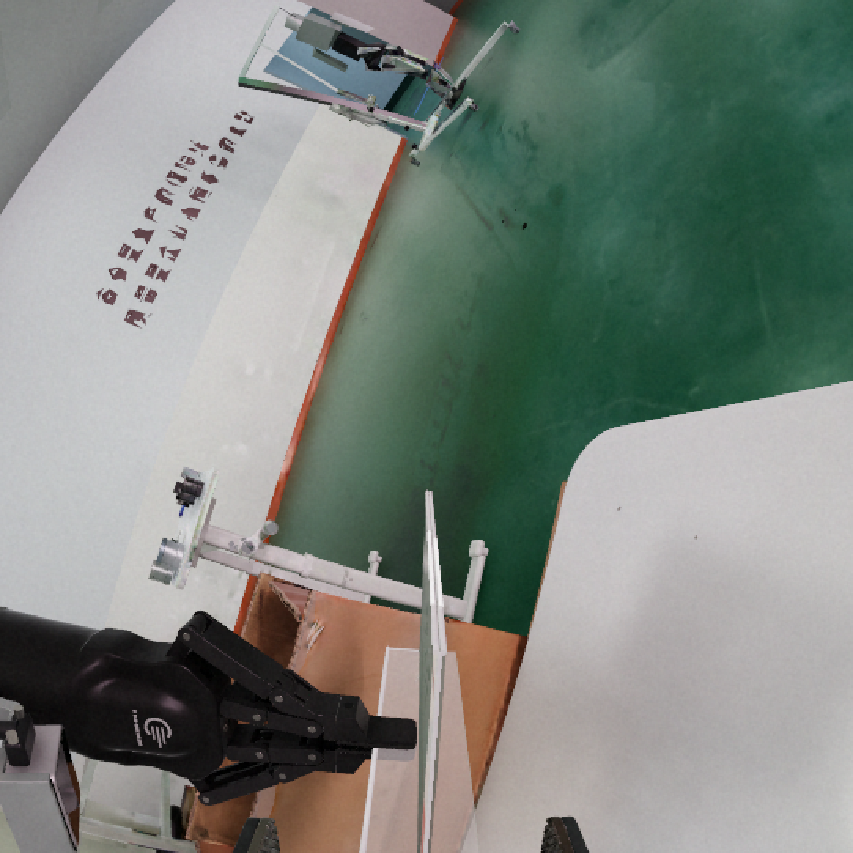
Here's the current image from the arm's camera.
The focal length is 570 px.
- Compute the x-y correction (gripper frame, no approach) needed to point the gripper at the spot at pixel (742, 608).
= right 8.5 inches, down 1.2 inches
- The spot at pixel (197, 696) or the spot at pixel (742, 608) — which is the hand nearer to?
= spot at pixel (197, 696)
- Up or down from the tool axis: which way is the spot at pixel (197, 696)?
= down
